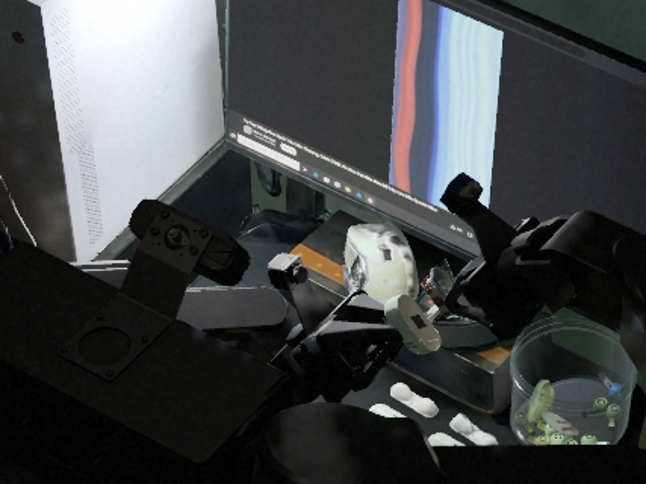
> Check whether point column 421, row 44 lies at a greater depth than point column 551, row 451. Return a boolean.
True
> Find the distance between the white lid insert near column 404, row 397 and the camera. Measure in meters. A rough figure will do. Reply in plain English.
The range from the camera to the white lid insert near column 404, row 397 is 2.9 meters.
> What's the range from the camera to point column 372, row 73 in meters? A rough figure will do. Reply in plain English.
Measured from the camera, point column 372, row 73 is 2.8 meters away.
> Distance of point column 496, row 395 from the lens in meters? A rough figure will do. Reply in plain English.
Relative to the camera, point column 496, row 395 sits at a depth of 2.9 meters.
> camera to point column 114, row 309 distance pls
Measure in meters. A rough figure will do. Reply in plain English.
Measured from the camera, point column 114, row 309 is 2.2 meters away.
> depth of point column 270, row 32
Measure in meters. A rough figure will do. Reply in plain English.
Looking through the camera, point column 270, row 32 is about 2.9 meters away.
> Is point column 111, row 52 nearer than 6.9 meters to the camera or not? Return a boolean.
True
